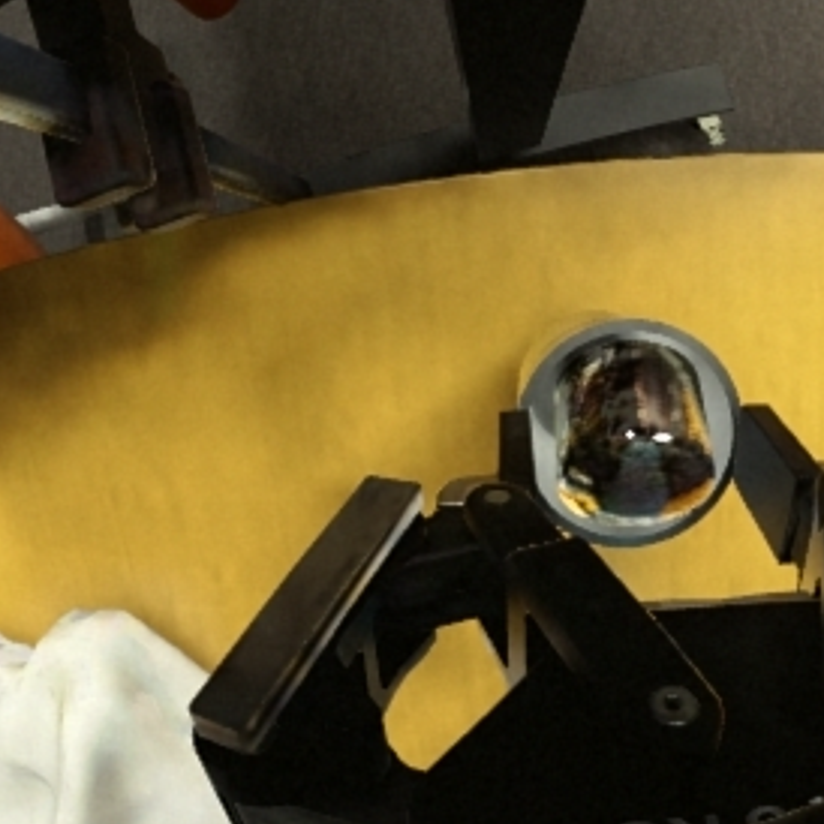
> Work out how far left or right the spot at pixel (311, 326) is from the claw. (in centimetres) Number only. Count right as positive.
-10.1
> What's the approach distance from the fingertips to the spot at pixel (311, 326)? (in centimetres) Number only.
8.9
